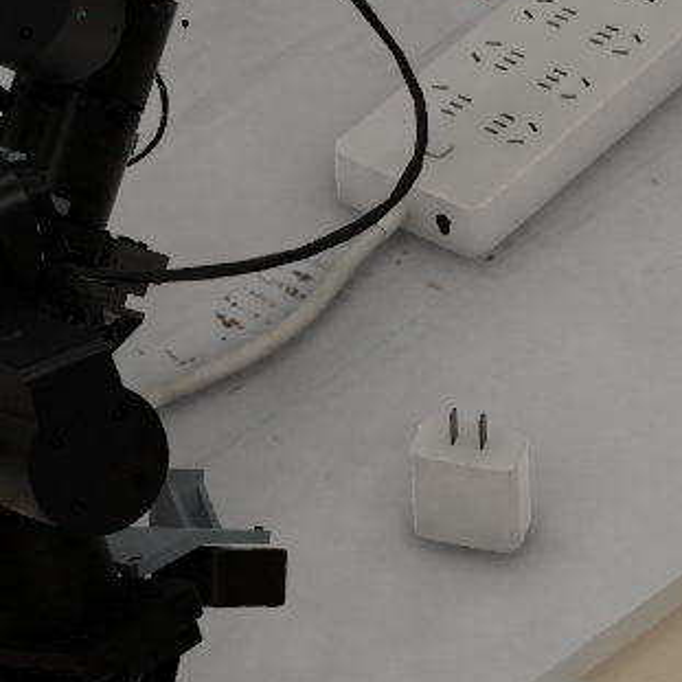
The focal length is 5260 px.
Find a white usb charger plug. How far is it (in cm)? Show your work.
Position in the image: (459, 494)
Edge pixels: (468, 421), (472, 548)
Size in pixels = √((472 - 468)² + (548 - 421)²) = 127 px
Real size ≈ 5.5 cm
Distance = focal length × real size / size in pixels = 5260 × 5.5 / 127 = 227.8 cm
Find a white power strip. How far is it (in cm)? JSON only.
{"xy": [492, 108], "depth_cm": 244.9}
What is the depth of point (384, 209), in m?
2.184
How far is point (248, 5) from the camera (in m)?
2.563
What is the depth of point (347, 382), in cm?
234.5
